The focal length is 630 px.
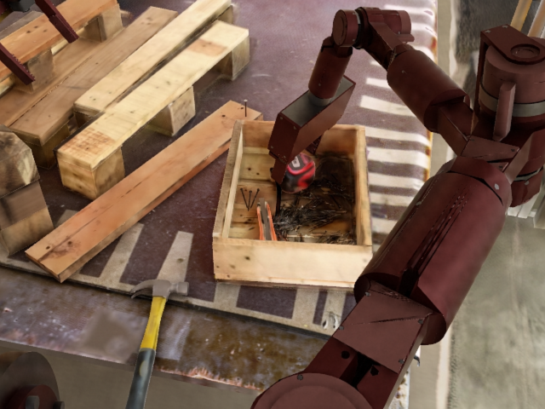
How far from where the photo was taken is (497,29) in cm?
58.5

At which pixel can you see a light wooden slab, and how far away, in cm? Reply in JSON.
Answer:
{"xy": [165, 106], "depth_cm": 125.1}

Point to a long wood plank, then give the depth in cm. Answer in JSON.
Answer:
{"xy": [148, 187], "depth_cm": 116.3}

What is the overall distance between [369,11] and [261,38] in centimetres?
75.4

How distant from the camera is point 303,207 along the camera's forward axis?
43.47 inches

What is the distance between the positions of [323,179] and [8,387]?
0.801 meters

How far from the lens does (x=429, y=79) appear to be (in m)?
0.739

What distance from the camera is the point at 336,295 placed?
101.3 cm

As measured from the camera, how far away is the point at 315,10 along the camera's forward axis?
5.629 feet

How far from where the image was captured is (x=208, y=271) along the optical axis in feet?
3.433

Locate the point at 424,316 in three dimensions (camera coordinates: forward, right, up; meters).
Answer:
(0.432, 0.104, -0.077)

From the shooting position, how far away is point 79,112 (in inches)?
48.76

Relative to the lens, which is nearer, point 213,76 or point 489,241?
point 489,241

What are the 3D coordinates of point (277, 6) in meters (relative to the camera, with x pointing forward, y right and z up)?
(1.732, 0.013, 0.545)

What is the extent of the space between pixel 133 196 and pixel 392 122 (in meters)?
0.573

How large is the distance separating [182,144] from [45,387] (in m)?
0.833

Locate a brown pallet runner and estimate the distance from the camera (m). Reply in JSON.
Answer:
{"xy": [70, 57], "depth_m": 1.382}

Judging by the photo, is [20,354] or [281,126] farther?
[281,126]

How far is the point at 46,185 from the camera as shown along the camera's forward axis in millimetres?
1196

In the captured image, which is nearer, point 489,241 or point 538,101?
point 489,241
